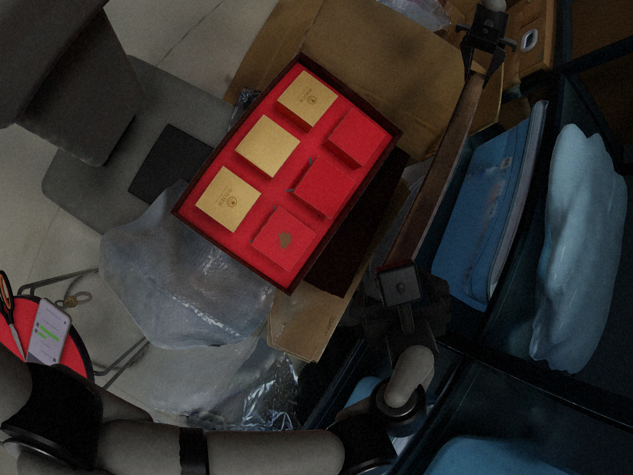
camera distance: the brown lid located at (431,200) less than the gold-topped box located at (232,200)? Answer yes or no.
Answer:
Yes.
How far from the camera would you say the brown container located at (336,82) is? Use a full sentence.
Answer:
The brown container located at (336,82) is at a depth of 54.2 centimetres.
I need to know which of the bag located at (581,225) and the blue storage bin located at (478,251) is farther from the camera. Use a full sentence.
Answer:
In terms of distance to the camera, between the bag located at (581,225) and the blue storage bin located at (478,251) the larger belongs to the blue storage bin.
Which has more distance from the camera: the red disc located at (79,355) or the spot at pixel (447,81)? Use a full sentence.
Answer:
From the camera's viewpoint, the farther of the spot at pixel (447,81) and the red disc located at (79,355) is the spot at pixel (447,81).
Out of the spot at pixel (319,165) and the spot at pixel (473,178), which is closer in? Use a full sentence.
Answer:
Measured from the camera, the closer of the spot at pixel (319,165) and the spot at pixel (473,178) is the spot at pixel (319,165).
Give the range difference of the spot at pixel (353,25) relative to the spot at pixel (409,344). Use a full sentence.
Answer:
From the camera, the spot at pixel (353,25) is more distant than the spot at pixel (409,344) by 25.8 centimetres.
